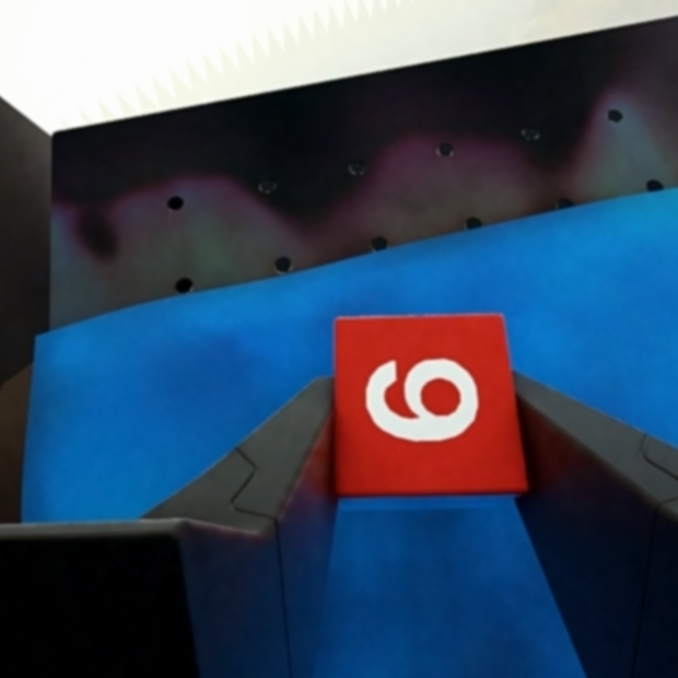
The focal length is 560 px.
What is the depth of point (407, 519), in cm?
13.6
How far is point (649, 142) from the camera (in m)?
0.186
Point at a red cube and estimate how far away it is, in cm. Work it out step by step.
Pixel: (436, 405)
Opposite edges: (428, 315), (431, 509)
Span in the image = √((431 − 428)² + (509 − 315)²) = 194 px
Physical span ≈ 3.4 cm
Depth = focal length × physical span ÷ span in the image = 560 × 3.4 ÷ 194 = 9.8 cm
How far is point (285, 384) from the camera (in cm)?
15.1
